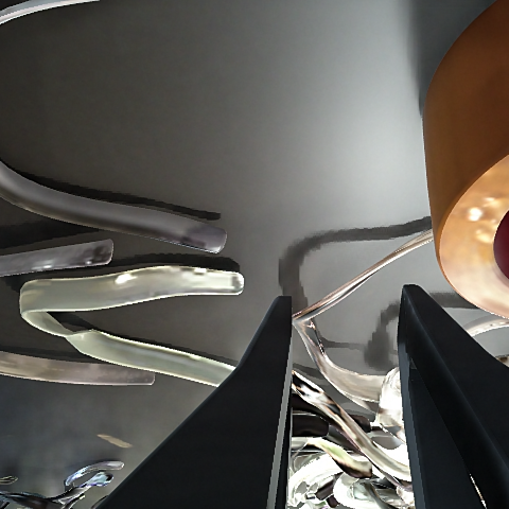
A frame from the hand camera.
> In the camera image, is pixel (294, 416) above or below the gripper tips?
below
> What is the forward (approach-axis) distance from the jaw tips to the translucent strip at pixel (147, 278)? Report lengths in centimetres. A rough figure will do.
10 cm
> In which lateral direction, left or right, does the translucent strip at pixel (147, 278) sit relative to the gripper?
left
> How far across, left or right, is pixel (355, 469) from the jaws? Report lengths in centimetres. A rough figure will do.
right 2 cm
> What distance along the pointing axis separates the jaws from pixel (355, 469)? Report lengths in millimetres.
122 mm
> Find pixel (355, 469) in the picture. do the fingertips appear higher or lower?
higher
